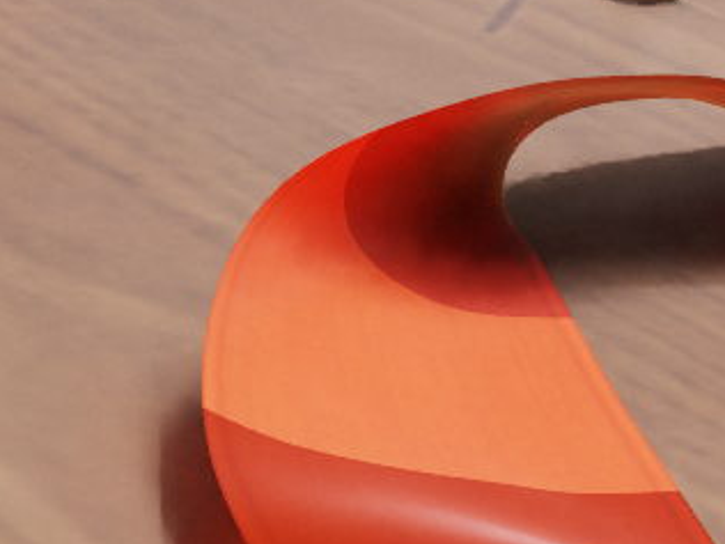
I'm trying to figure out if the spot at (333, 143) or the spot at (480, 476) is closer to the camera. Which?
the spot at (480, 476)
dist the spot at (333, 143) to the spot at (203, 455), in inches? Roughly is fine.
4 inches
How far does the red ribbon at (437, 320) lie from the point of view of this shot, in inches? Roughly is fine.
13 inches
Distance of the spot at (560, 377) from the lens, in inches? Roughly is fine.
13 inches
